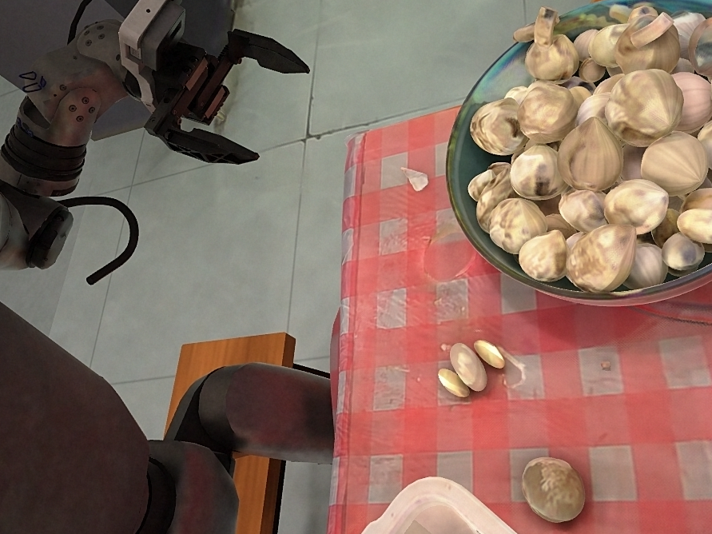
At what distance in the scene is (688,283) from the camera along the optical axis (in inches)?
17.37

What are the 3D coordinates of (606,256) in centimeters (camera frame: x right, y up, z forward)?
(15.9, 0.7, 44.8)

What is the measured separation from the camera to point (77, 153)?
63.1 cm

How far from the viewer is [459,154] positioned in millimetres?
582

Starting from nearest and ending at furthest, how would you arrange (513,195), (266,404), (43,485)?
(43,485) → (513,195) → (266,404)

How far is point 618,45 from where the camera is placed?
0.501 m

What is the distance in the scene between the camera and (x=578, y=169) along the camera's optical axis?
1.575 feet

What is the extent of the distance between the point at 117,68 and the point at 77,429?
0.280 meters

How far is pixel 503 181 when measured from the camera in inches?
21.33

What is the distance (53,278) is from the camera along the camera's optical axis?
83.65 inches

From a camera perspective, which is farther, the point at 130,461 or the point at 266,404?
the point at 266,404

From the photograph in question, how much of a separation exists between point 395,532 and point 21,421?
245 mm

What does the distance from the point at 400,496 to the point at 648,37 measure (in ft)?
1.144

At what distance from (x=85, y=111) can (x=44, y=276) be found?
1.700 meters

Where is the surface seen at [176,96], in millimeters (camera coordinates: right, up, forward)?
(-140, 134, 563)

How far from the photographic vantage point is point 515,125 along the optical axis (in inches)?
22.00

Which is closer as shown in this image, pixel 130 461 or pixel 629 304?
pixel 629 304
